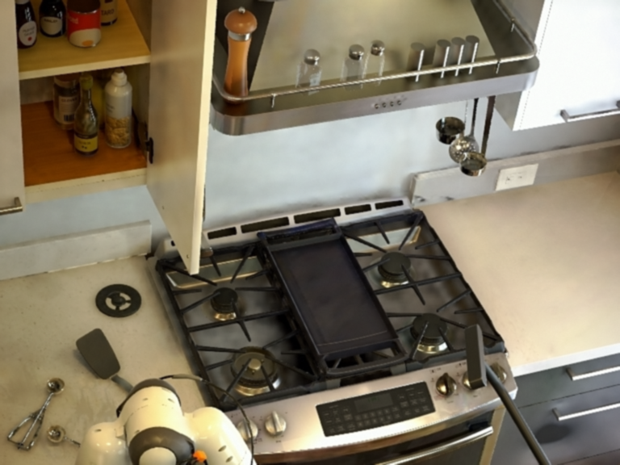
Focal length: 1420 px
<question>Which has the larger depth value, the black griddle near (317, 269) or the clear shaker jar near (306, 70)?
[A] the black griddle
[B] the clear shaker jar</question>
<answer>A</answer>
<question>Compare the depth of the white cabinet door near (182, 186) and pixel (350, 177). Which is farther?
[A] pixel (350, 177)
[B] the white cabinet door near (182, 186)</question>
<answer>A</answer>
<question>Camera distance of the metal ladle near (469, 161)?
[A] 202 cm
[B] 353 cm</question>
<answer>B</answer>
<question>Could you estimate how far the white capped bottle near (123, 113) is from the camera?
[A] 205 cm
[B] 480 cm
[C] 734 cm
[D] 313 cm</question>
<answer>D</answer>
